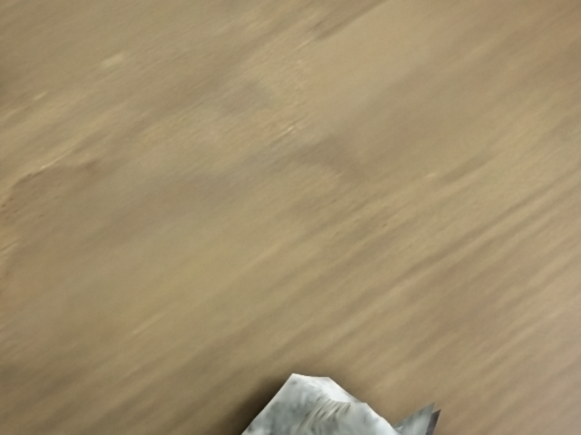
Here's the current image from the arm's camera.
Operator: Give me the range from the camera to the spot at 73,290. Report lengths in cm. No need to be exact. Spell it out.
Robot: nineteen centimetres
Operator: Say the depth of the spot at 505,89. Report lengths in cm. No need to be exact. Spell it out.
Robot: twenty-one centimetres
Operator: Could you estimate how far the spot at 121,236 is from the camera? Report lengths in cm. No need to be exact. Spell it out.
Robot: twenty centimetres
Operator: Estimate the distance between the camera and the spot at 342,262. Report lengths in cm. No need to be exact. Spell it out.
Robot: nineteen centimetres
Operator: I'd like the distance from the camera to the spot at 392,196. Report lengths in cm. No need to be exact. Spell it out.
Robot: twenty centimetres
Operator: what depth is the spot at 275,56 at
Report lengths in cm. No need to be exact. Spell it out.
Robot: twenty-two centimetres
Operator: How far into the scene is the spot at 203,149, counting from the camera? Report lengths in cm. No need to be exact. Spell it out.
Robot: twenty-one centimetres
